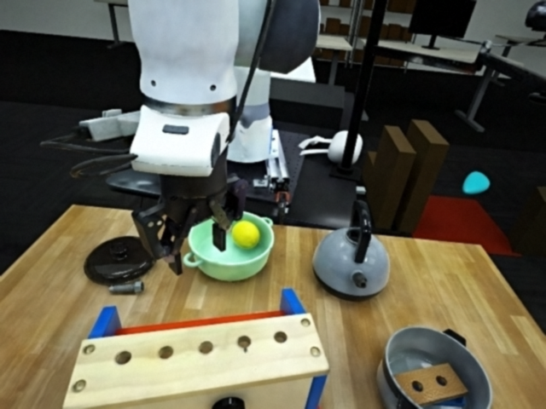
(1) If I'm looking through this camera, how far away is the wooden plate at 458,390? Reply in plain English.
Solution: The z-distance from the camera to the wooden plate at 458,390 is 425 millimeters.
(2) how far away is the black pot lid at 106,259 from the camera in this shot
Reply in plain English.
Solution: In camera coordinates, the black pot lid at 106,259 has a depth of 581 millimeters.
(3) What's the as-the-crow-flies distance from the wooden plate at 458,390 to the black pot lid at 106,259? Reply in plain English.
Solution: The direct distance between the wooden plate at 458,390 and the black pot lid at 106,259 works out to 572 millimeters.
(4) Depth comparison between the yellow toy lemon at 251,234 and the point at 359,278: which is farther? Reply in plain English.
Solution: Given the yellow toy lemon at 251,234 and the point at 359,278, the farther one from the lens is the yellow toy lemon at 251,234.
(5) How far away does the grey bolt at 138,285 sit from the point where this was shot? Reply in plain English.
Solution: The depth at the grey bolt at 138,285 is 539 millimeters.
(6) Does the point at 444,400 fall at a range of less than 200 millimeters from the camera? True or false?
Solution: False
(7) The grey kettle at 367,269 vs the point at 229,26, which is nearer the lens? Reply in plain English.
Solution: Between the grey kettle at 367,269 and the point at 229,26, the one more in the foreground is the point at 229,26.
